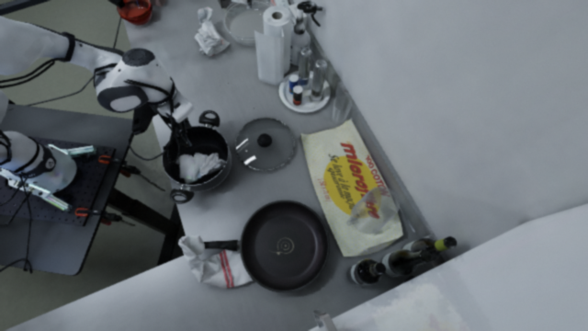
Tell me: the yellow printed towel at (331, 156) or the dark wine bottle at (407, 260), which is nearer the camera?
The dark wine bottle
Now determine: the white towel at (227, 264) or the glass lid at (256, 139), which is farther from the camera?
The glass lid
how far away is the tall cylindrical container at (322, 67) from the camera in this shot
Approx. 1154 millimeters
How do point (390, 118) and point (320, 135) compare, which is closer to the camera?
Point (390, 118)
